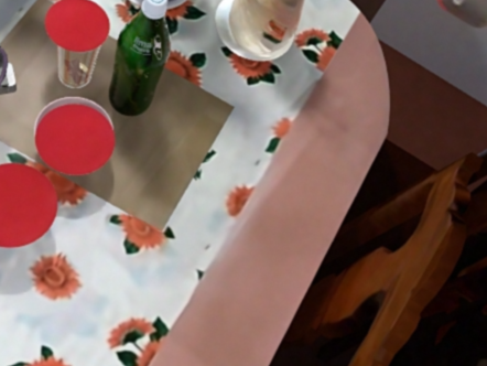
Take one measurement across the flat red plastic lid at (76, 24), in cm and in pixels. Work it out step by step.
Actual size ≈ 10.4 cm
Edges: (45, 24), (110, 24)
Apparent size = 110 - 45 = 65 px
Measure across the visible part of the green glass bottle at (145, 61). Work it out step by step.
Actual size ≈ 7.9 cm
Edges: (115, 53), (163, 67)
Apparent size = √((163 - 115)² + (67 - 53)²) = 50 px
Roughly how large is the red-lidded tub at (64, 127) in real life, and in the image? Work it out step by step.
Actual size ≈ 12.4 cm
Edges: (35, 139), (114, 139)
Apparent size = 114 - 35 = 79 px
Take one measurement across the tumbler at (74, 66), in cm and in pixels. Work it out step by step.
Actual size ≈ 6.2 cm
Edges: (58, 66), (94, 66)
Apparent size = 94 - 58 = 36 px
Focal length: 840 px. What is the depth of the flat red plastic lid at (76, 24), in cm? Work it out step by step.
Distance from the camera = focal length × actual size / apparent size = 840 × 10.4 / 65 = 134.4 cm
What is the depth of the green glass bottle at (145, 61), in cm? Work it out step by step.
Distance from the camera = focal length × actual size / apparent size = 840 × 7.9 / 50 = 132.7 cm
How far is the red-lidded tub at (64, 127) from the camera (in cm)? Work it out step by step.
Distance from the camera = focal length × actual size / apparent size = 840 × 12.4 / 79 = 131.8 cm
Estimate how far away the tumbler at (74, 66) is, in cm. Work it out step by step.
Distance from the camera = focal length × actual size / apparent size = 840 × 6.2 / 36 = 144.7 cm
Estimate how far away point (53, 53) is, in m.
1.508
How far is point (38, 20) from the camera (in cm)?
152.9
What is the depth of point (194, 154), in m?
1.496
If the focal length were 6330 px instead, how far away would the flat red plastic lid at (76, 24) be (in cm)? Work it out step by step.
Distance from the camera = focal length × actual size / apparent size = 6330 × 10.4 / 65 = 1012.8 cm
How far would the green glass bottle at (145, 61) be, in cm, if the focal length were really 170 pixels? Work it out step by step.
Distance from the camera = focal length × actual size / apparent size = 170 × 7.9 / 50 = 26.9 cm
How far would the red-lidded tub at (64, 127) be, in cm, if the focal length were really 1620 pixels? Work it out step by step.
Distance from the camera = focal length × actual size / apparent size = 1620 × 12.4 / 79 = 254.3 cm
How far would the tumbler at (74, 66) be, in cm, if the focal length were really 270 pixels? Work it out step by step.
Distance from the camera = focal length × actual size / apparent size = 270 × 6.2 / 36 = 46.5 cm
